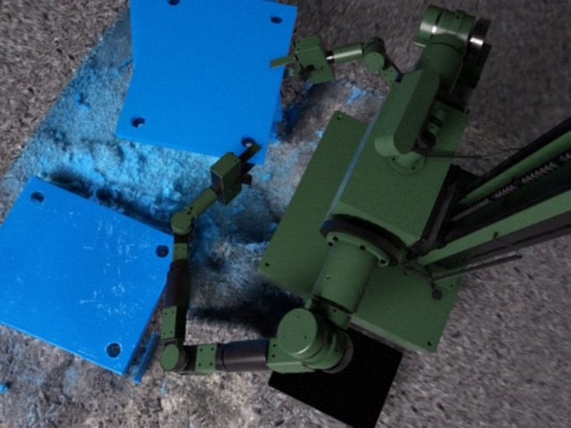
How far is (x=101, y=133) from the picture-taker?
1.566 metres

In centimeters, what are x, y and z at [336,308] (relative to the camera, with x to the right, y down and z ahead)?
(9.3, 17.2, 87.3)

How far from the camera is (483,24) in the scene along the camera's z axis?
3.362 ft

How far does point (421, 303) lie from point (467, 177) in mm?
387

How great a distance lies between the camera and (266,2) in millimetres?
1434

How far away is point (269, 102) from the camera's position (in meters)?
1.352

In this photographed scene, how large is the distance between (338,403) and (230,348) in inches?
17.84

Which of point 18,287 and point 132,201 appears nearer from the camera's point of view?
point 18,287

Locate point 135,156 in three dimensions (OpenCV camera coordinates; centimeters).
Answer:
(-48.2, -18.5, 154.2)

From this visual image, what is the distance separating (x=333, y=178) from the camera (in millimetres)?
1336

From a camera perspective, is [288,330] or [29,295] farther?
[29,295]

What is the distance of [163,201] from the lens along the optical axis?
151.6cm

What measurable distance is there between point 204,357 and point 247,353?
0.129 m

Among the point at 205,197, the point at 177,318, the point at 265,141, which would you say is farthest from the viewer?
the point at 265,141

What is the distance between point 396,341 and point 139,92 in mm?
1014

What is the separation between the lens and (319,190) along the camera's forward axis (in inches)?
52.16

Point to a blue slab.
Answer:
(190, 93)

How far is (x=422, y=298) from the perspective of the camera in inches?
50.18
